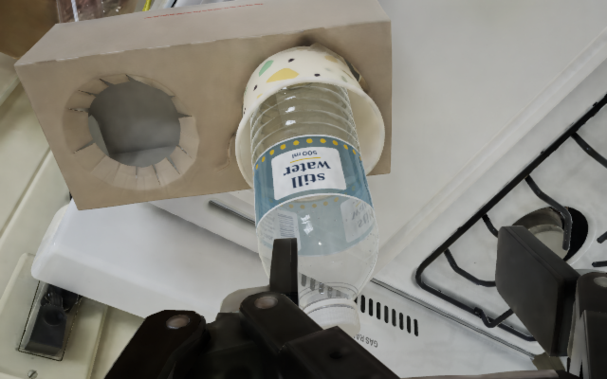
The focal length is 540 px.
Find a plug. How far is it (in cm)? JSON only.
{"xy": [45, 331], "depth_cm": 40.1}
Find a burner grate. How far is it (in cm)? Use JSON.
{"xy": [477, 215], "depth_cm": 56.0}
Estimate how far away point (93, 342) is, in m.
0.442
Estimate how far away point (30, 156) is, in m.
0.572
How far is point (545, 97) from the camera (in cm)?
43.7
